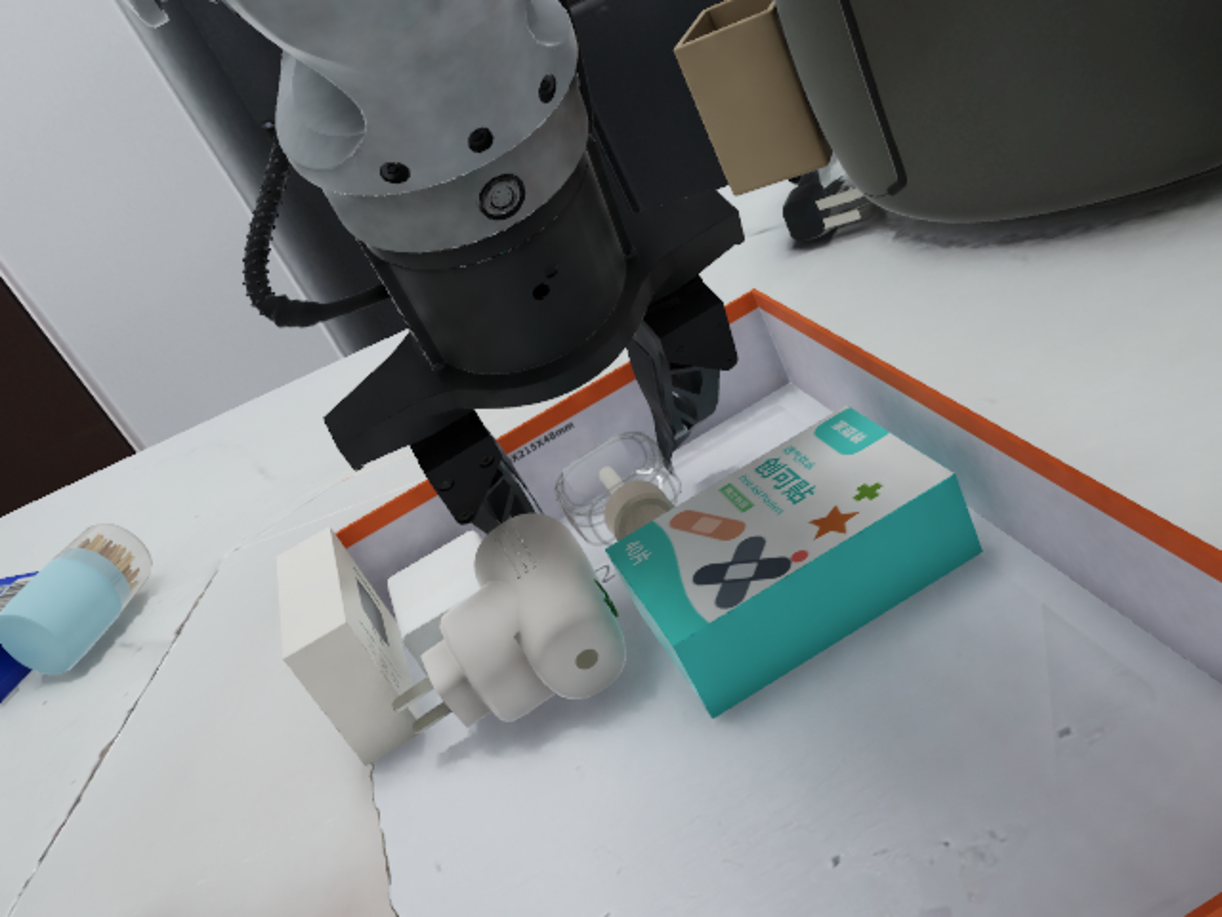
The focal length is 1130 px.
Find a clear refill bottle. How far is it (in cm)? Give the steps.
Pixel: (642, 459)
Opposite edges: (567, 518), (665, 456)
Span in pixels = sqrt((665 - 567)^2 + (518 - 456)^2) = 116 px
True span ≈ 4.5 cm
Distance = focal length * true span / span in pixels = 1130 * 4.5 / 116 = 43.8 cm
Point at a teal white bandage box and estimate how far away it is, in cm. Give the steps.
Pixel: (726, 570)
Opposite edges: (656, 635), (936, 462)
Span in pixels = sqrt((936 - 656)^2 + (635 - 462)^2) = 329 px
True span ≈ 9.9 cm
Distance = focal length * true span / span in pixels = 1130 * 9.9 / 329 = 34.0 cm
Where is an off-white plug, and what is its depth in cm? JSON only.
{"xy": [508, 625], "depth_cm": 35.6}
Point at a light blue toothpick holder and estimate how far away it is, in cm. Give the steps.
Pixel: (81, 600)
Opposite edges: (16, 658), (101, 574)
Span in pixels = sqrt((101 - 16)^2 + (658 - 574)^2) = 120 px
True span ≈ 5.7 cm
Distance = focal length * true span / span in pixels = 1130 * 5.7 / 120 = 53.7 cm
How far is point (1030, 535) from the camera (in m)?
0.332
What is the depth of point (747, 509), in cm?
36.4
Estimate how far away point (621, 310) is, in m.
0.344
